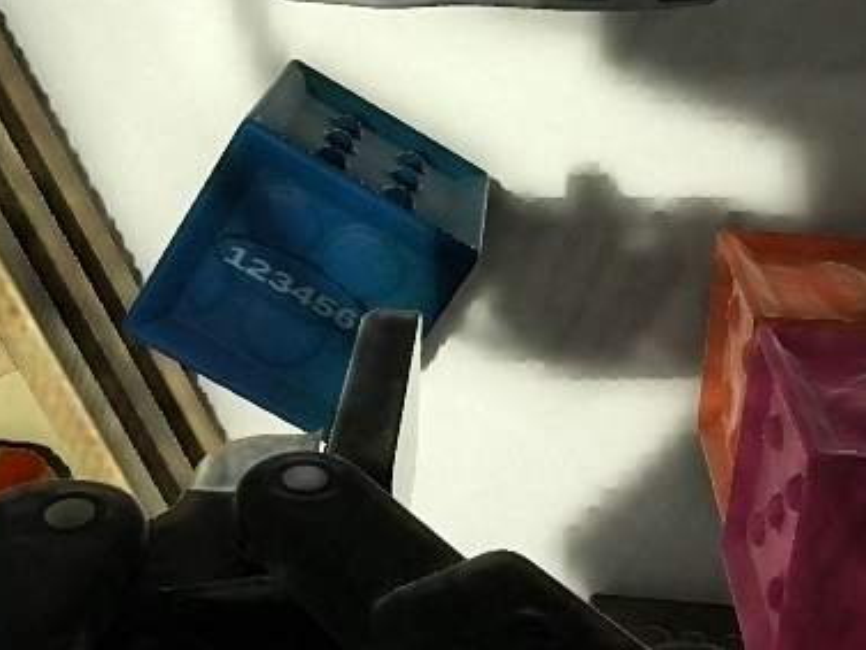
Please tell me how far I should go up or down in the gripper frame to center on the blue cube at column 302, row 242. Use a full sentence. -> In the gripper's frame, the vertical correction needed to align with the blue cube at column 302, row 242 is 2.2 cm down.
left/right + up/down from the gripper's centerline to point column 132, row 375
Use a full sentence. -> The gripper is lined up with point column 132, row 375 once it moves 11.8 cm to the left and 6.5 cm down.
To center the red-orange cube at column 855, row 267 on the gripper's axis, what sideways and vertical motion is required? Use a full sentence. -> In the gripper frame, pointing the fingers straight at the red-orange cube at column 855, row 267 calls for a shift of 4.7 cm to the right and 4.2 cm down.
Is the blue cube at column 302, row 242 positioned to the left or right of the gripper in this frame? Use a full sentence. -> The blue cube at column 302, row 242 is positioned to the gripper's left.
